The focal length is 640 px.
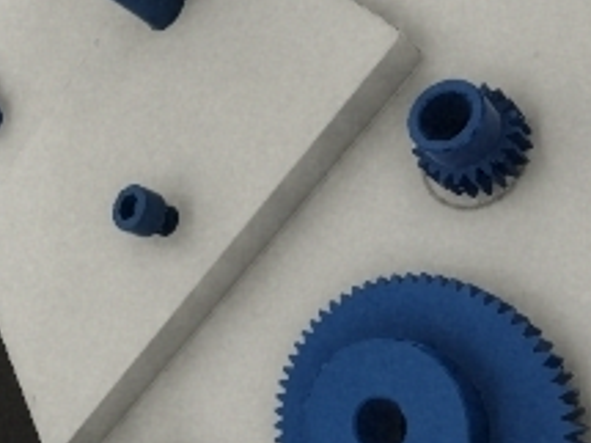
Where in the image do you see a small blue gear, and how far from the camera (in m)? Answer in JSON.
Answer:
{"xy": [476, 127], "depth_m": 0.127}

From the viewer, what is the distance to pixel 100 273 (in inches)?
7.35

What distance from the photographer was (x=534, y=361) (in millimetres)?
121

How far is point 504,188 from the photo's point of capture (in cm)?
14.2

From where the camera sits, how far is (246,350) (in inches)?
6.60

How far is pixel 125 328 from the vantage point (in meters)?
0.175

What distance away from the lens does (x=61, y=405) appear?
0.181 metres
